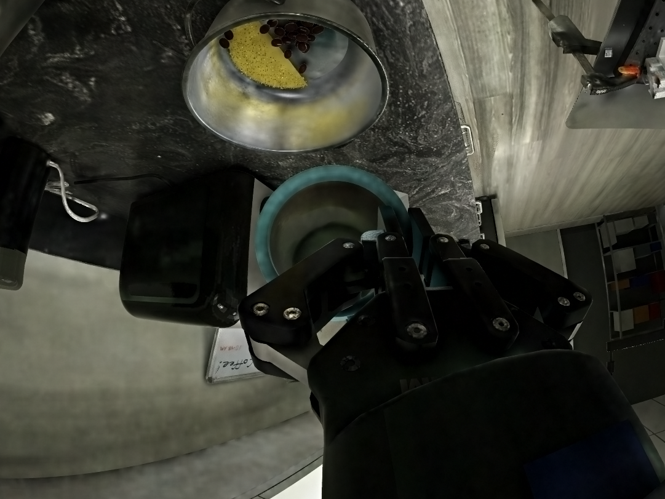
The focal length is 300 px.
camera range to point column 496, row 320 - 3 in
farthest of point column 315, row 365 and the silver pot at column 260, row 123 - the silver pot at column 260, row 123
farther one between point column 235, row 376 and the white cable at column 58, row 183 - point column 235, row 376
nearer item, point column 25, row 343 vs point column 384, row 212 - point column 384, row 212
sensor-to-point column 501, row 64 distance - 41 in
